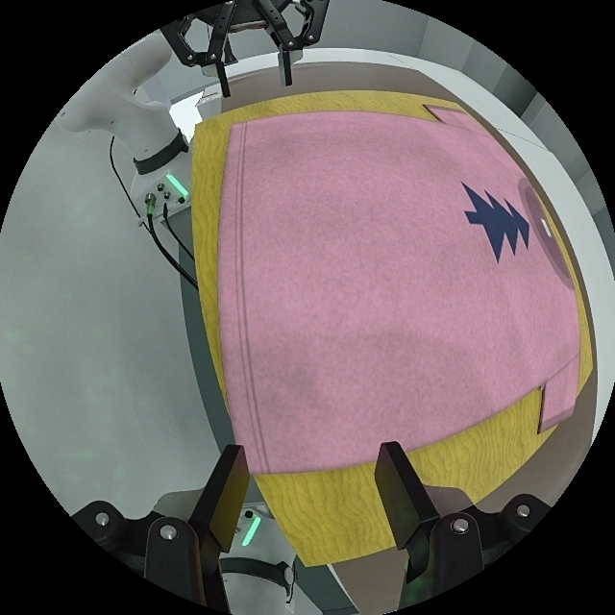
### What's farther from the viewpoint: the spot at x=349, y=165 or the spot at x=352, y=283?
The spot at x=349, y=165 is further.

### How far away from the viewer does the spot at x=387, y=339 sit, in inches?
That's 4.8 in.

### Which is further off, the spot at x=407, y=212 or the spot at x=350, y=94?
The spot at x=350, y=94, by depth.

